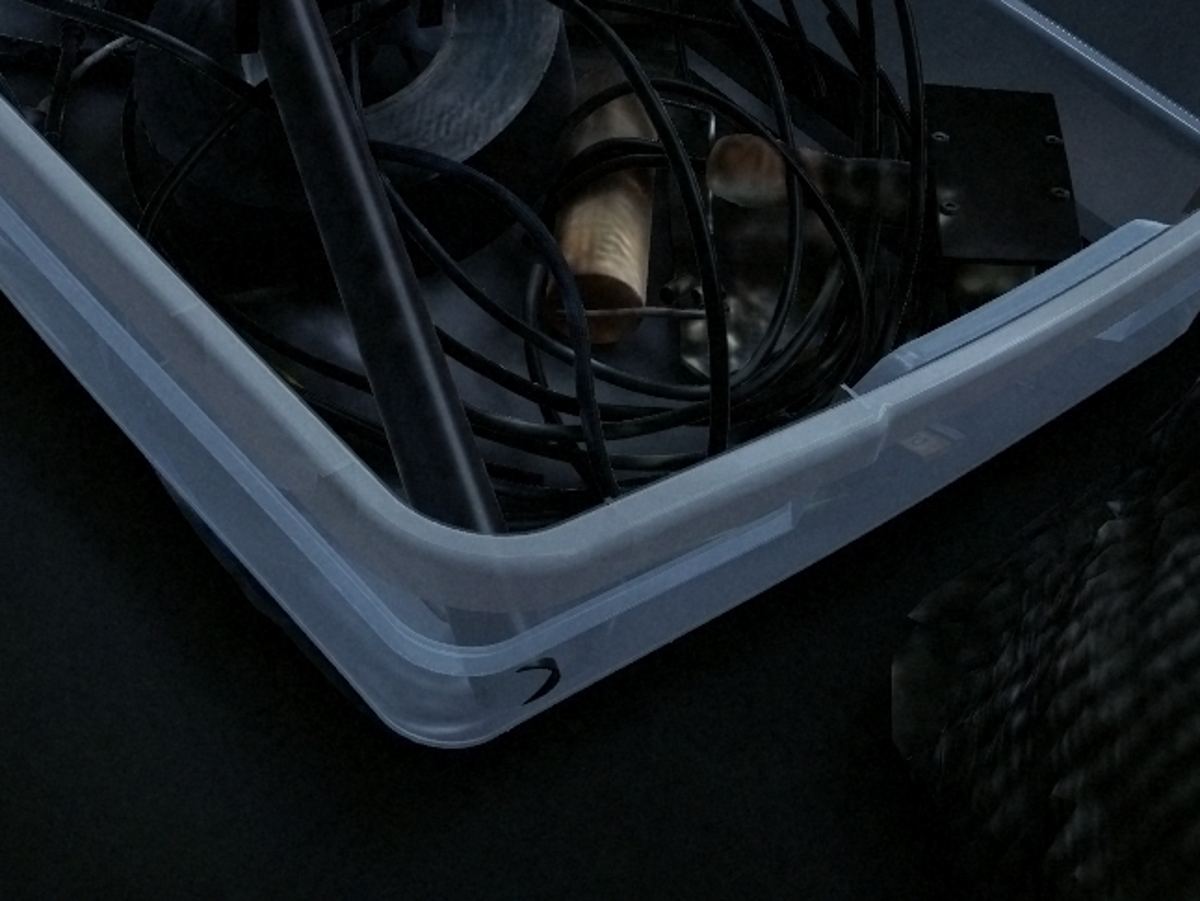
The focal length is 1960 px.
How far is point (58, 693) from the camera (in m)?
0.568
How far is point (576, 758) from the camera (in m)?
0.563
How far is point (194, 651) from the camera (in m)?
0.583
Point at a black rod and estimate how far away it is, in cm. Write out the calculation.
Pixel: (383, 339)
Opposite edges: (321, 241), (393, 216)
Span in pixels = sqrt((393 - 321)^2 + (241 - 216)^2) = 76 px
True span: about 2.4 cm
Depth = focal length * true span / span in pixels = 1960 * 2.4 / 76 = 61.9 cm
